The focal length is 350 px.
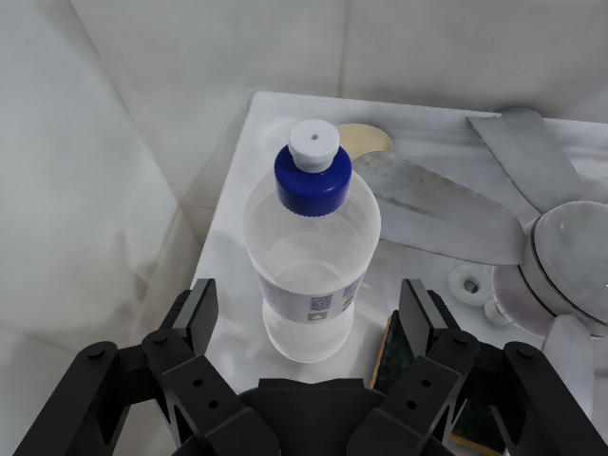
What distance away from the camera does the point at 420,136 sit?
37.8cm

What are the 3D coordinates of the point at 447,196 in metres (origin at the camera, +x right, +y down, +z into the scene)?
(0.104, -0.023, 0.256)

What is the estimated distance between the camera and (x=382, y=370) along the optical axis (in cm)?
23.5

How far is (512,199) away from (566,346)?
8.05 inches

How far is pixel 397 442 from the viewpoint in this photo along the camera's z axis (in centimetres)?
7.7

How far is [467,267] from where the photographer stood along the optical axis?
385 millimetres

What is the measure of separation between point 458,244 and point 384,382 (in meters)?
0.108

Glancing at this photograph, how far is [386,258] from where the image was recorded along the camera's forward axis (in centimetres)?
38.0

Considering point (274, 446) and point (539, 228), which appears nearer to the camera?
point (274, 446)

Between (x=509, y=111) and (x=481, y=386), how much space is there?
13.15 inches

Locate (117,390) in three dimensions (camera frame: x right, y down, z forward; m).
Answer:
(-0.060, 0.052, 0.114)

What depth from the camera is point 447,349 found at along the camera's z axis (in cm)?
11.5

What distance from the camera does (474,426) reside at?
0.708 feet

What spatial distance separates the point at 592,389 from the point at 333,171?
0.743 ft

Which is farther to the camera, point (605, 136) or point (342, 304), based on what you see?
point (605, 136)

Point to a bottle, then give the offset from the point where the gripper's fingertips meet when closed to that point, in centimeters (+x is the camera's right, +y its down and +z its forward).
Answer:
(294,259), offset (-0.6, -1.8, -4.2)

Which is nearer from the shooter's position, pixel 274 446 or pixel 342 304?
pixel 274 446

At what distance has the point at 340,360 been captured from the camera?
26.5cm
